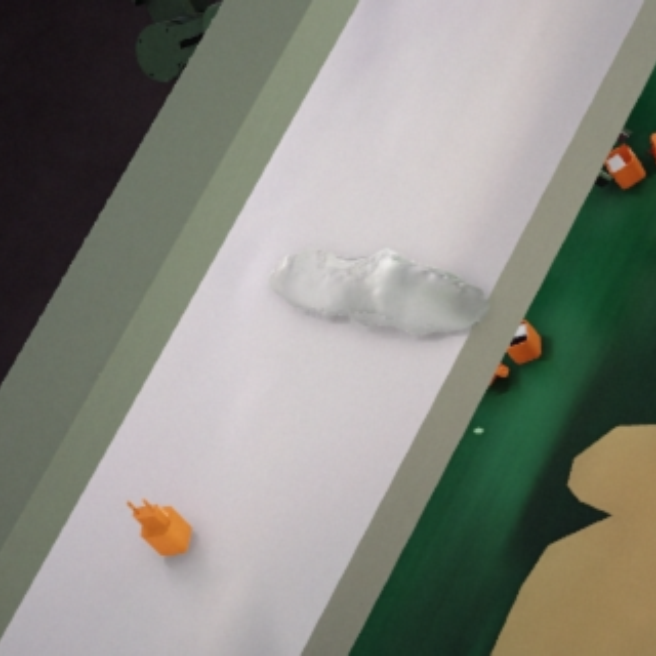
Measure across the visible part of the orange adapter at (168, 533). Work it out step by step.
True span ≈ 6.2 cm
Edges: (141, 506), (186, 551)
Apparent span = sqrt((186 - 141)^2 + (551 - 506)^2) = 64 px
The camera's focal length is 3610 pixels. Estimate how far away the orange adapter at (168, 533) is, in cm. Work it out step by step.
Distance = focal length * true span / apparent span = 3610 * 6.2 / 64 = 349.7 cm
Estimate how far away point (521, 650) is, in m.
3.669
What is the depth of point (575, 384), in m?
3.981
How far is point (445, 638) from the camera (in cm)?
386.3
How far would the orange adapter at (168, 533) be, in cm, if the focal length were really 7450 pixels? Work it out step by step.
Distance = focal length * true span / apparent span = 7450 * 6.2 / 64 = 721.7 cm
